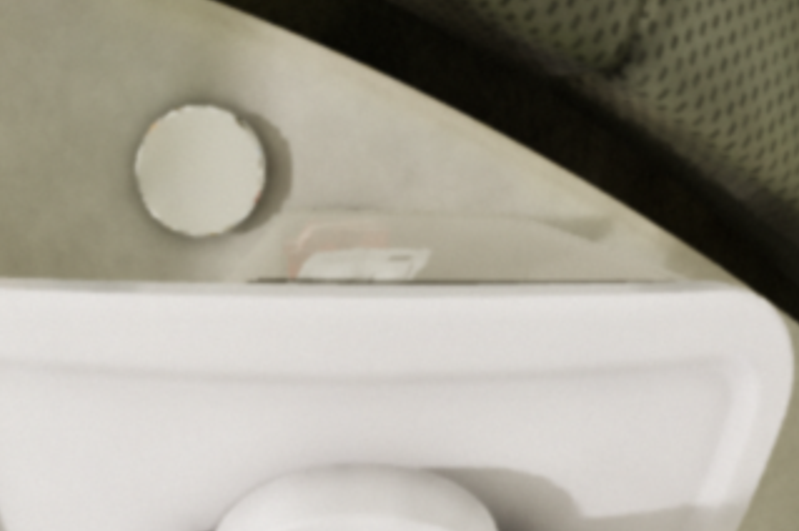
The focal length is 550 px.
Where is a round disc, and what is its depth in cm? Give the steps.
Position in the image: (184, 176)
Edges: (200, 105), (200, 234)
Apparent size = 234 − 105 = 129 px
Actual size ≈ 6.3 cm
Distance from the camera = focal length × actual size ÷ apparent size = 550 × 6.3 ÷ 129 = 26.9 cm
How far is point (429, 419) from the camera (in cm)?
7.5
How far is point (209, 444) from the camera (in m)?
0.077
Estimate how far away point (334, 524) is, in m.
0.066
